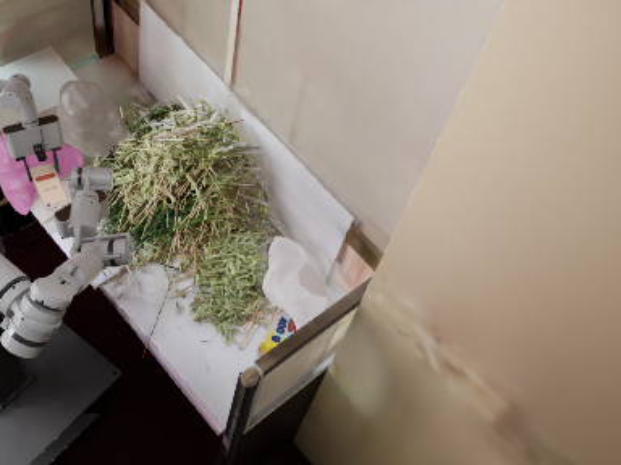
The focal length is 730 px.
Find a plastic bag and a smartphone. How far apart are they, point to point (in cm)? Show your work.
Plastic bag: at (295, 270), depth ≈ 222.2 cm
Smartphone: at (54, 184), depth ≈ 226.2 cm
Gap across the image ≈ 78.9 cm
Depth gap = 226.2 - 222.2 = 4.0 cm
Distance = √(gap across the image² + depth gap²) = √(78.9² + 4.0²) = 79.0 cm
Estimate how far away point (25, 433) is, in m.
2.39
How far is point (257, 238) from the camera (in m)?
2.34
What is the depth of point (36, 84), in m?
2.42
